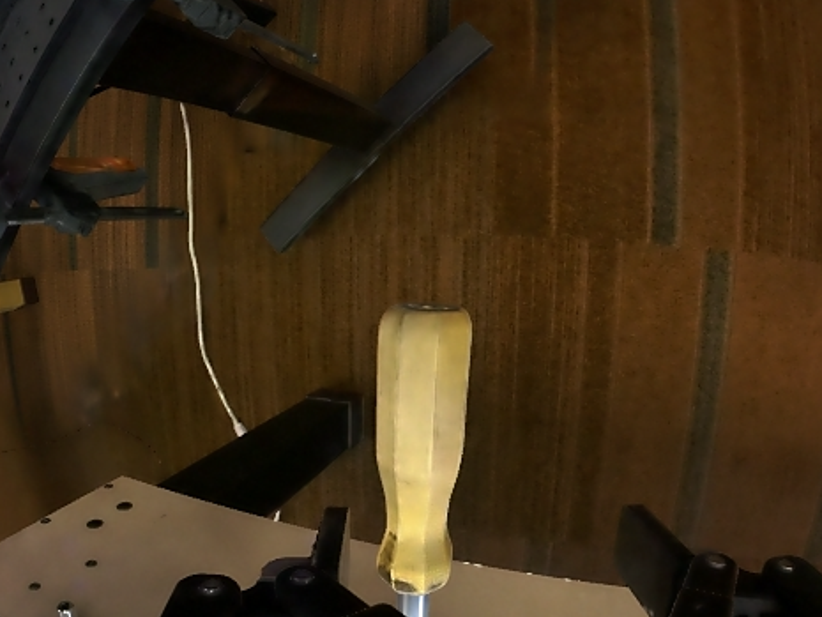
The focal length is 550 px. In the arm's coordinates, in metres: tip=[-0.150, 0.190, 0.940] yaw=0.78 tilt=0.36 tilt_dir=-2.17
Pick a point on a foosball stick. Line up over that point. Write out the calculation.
Foosball stick: pixel (411, 457)
Spot straight below the gripper: (576, 288)
Offset right in the image ~ -0.037 m
Offset up in the image ~ 0.000 m
Image right, in the arm's axes = (cos(yaw), sin(yaw)) = (cos(0.78), sin(0.78)) = (0.711, 0.703)
Image up, in the arm's axes = (-sin(yaw), cos(yaw)) = (-0.703, 0.711)
Move = offset right * image right + offset up * image up = -0.037 * (0.711, 0.703) + 0.000 * (-0.703, 0.711) = (-0.026, -0.026) m
Target = tip + move = (-0.150, 0.190) + (-0.026, -0.026) = (-0.176, 0.164) m
Length of the move = sqrt((-0.026)**2 + (-0.026)**2) = 0.037 m
Lined up before the move (within 0.02 m)? 0.037 >= 0.02, so no
